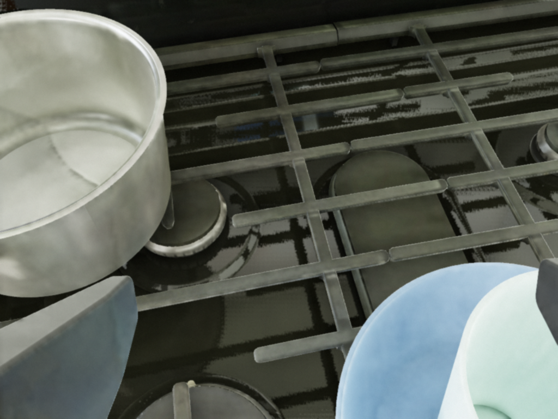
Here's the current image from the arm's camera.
| the stove grate seen at x=533, y=233 vs the point at x=456, y=167 farther | the point at x=456, y=167 |
| the point at x=14, y=199 distance from lens | 38.4cm |
| range to the point at x=319, y=184 | 46.7cm |
| camera-to-point at x=167, y=340 distance | 39.0cm |
| the stove grate seen at x=533, y=233 ↔ the point at x=289, y=182 distance | 20.5cm |
| depth at the point at x=530, y=122 | 42.7cm |
| the point at x=14, y=199 ↔ the point at x=319, y=184 distance | 24.7cm |
